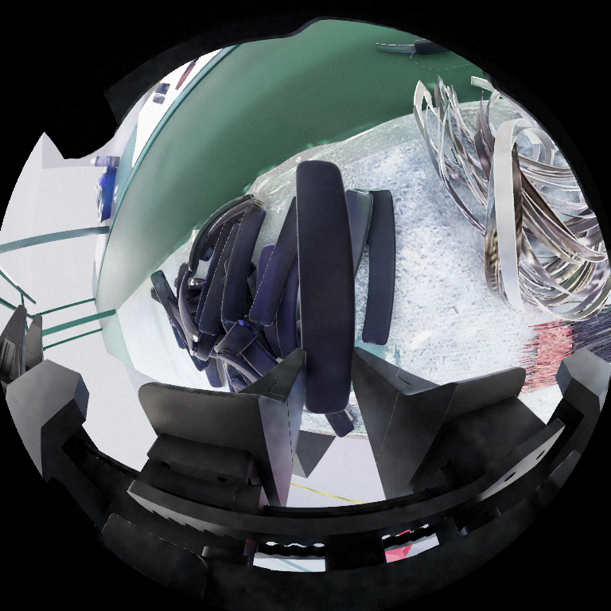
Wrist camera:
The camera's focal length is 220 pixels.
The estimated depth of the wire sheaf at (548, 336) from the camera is 10.9 cm.
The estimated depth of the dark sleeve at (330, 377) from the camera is 10.0 cm.
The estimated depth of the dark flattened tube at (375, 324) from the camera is 19.1 cm.
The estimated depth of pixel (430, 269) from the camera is 17.1 cm.
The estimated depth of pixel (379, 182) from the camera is 17.5 cm.
